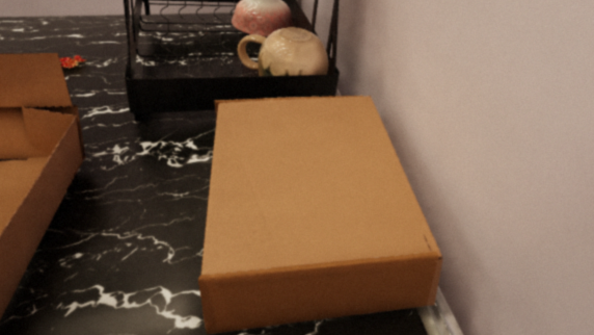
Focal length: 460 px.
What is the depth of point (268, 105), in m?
0.53
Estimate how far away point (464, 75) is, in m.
0.39
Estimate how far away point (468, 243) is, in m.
0.41
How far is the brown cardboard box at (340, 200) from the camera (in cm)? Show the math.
Actual span: about 18.3 cm
Endpoints: (206, 217), (413, 191)
Span in pixels = sqrt((413 - 206)^2 + (217 - 191)^2) = 209 px
Depth = focal length * actual span / span in pixels = 460 * 18.3 / 209 = 40.3 cm
